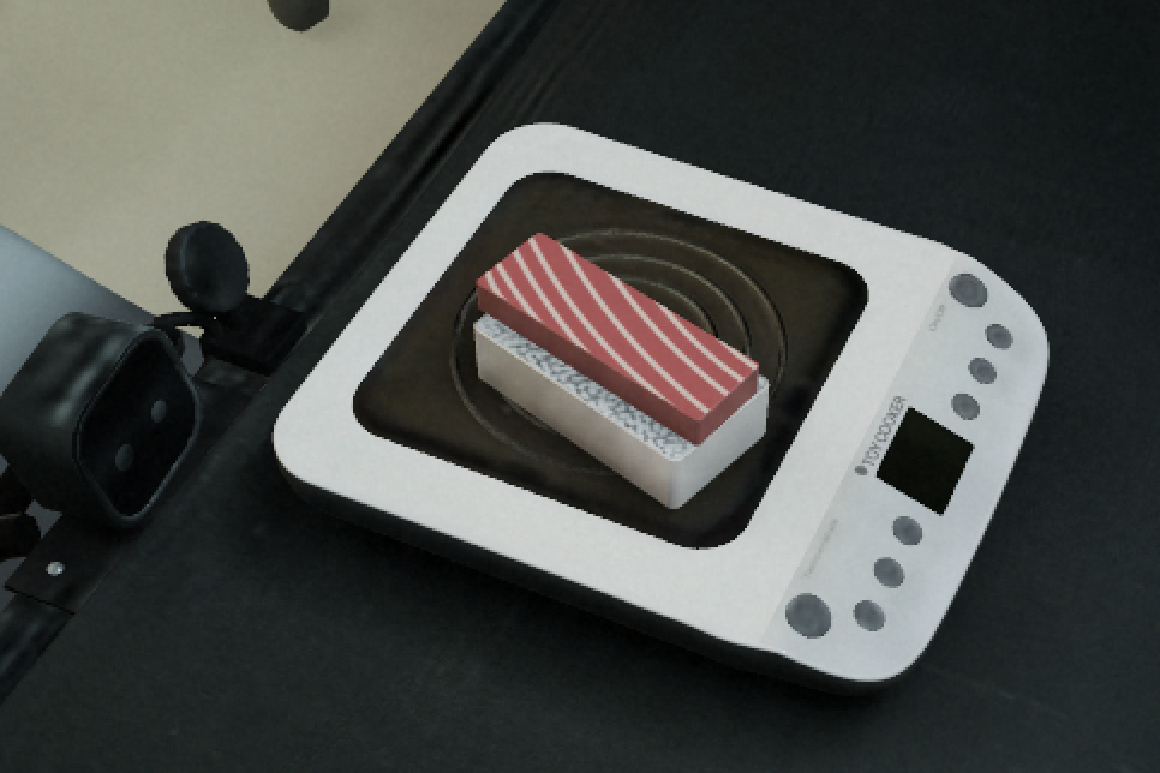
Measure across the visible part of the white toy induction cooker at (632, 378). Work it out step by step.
Real size: about 18.2 cm
Endpoints: (382, 283), (994, 515)
Size in the image = sqrt((994 - 382)^2 + (515 - 283)^2) = 654 px
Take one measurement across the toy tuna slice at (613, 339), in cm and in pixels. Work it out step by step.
Real size: about 2.7 cm
Endpoints: (589, 379), (643, 293)
Size in the image = sqrt((643 - 589)^2 + (379 - 293)^2) = 102 px
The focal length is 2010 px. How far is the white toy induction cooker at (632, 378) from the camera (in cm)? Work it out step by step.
Depth = focal length * real size / size in the image = 2010 * 18.2 / 654 = 55.9 cm
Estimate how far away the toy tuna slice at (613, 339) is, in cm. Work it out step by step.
Depth = focal length * real size / size in the image = 2010 * 2.7 / 102 = 53.2 cm
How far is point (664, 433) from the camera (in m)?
0.505
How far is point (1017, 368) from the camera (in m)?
0.566
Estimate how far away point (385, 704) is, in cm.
51.2
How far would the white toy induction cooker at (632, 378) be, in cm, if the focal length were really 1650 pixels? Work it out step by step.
Depth = focal length * real size / size in the image = 1650 * 18.2 / 654 = 45.9 cm
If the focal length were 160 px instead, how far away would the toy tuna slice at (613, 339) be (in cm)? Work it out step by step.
Depth = focal length * real size / size in the image = 160 * 2.7 / 102 = 4.2 cm
